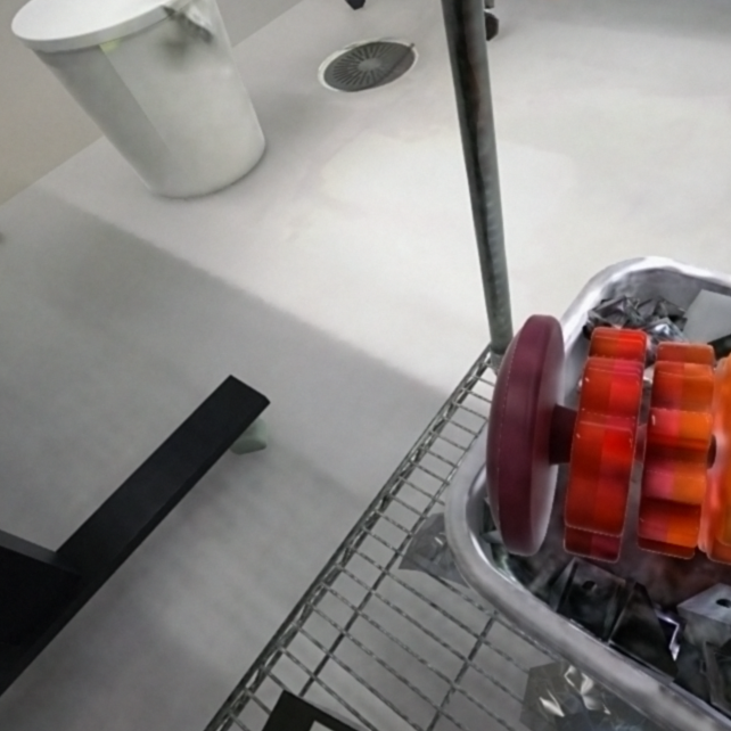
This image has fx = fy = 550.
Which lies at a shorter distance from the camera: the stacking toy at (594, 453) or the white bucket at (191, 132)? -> The stacking toy.
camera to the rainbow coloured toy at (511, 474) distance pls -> 0.280 m.
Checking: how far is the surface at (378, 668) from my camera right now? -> 0.575 m.
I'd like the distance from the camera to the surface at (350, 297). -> 0.900 m.
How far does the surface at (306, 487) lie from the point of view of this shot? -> 0.722 m.
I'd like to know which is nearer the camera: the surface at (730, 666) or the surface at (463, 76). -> The surface at (730, 666).
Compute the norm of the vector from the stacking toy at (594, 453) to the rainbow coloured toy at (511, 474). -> 0.044 m.
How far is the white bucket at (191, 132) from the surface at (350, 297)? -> 0.467 m.
